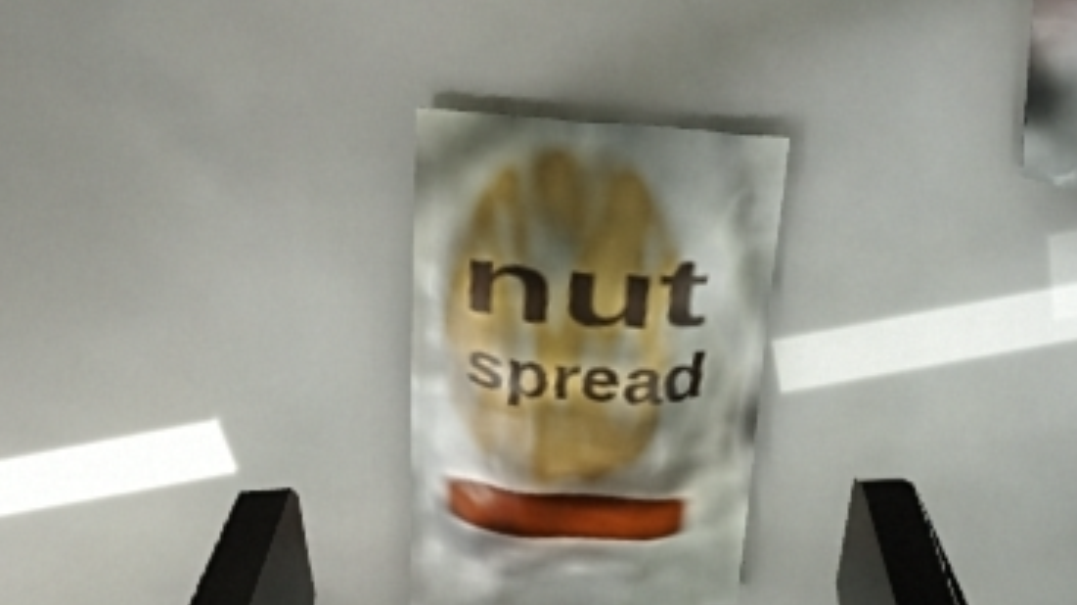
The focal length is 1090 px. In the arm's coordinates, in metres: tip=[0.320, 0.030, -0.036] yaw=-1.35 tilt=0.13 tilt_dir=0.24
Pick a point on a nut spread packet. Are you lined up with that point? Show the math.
Nut spread packet: at (644, 392)
Where the gripper would land: (583, 391)
Error right in the picture ~ 0.008 m
Error up in the picture ~ -0.001 m
Picture right, in the arm's axes = (cos(yaw), sin(yaw)) = (cos(-1.35), sin(-1.35)) = (0.219, -0.976)
Picture up, in the arm's axes = (-sin(yaw), cos(yaw)) = (0.976, 0.219)
Move = error right * picture right + error up * picture up = 0.008 * (0.219, -0.976) + (-0.001) * (0.976, 0.219) = (0.001, -0.008) m
Goal = tip + move = (0.320, 0.030) + (0.001, -0.008) = (0.321, 0.022) m
Length of the move = sqrt(0.001**2 + (-0.008)**2) = 0.008 m
Lined up (within 0.02 m)? 0.008 < 0.02, so yes
